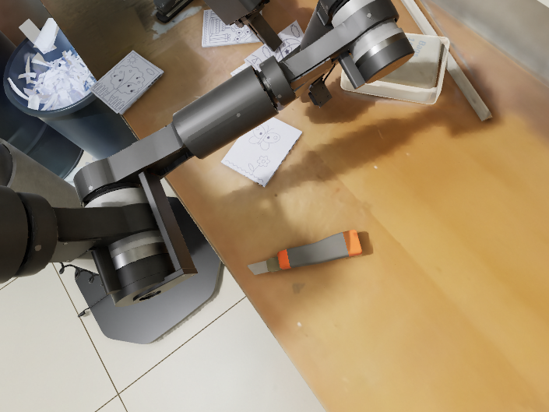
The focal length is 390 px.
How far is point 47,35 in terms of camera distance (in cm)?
126.5

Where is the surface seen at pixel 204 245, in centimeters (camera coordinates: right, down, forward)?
(-26.4, 15.0, 146.8)

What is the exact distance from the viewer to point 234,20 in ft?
2.143

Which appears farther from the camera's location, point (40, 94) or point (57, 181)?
point (40, 94)

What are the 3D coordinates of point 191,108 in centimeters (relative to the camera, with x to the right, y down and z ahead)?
(-8.9, -10.4, 41.6)

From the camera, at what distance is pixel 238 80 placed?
1.322ft

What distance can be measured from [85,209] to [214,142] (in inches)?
5.75

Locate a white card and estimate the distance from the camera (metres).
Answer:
[250, 158], 0.677 metres

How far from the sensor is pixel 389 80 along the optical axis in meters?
0.660

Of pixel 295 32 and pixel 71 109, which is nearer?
pixel 295 32

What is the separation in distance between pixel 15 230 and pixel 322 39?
32.3cm

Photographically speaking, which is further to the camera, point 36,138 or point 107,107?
point 36,138

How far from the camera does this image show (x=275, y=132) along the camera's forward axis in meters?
0.689

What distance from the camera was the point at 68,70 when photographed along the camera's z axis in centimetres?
128.2

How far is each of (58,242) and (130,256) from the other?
0.076 metres

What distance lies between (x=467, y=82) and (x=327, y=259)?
0.398 meters

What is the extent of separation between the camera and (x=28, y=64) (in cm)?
133.2

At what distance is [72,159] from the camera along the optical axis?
66.19 inches
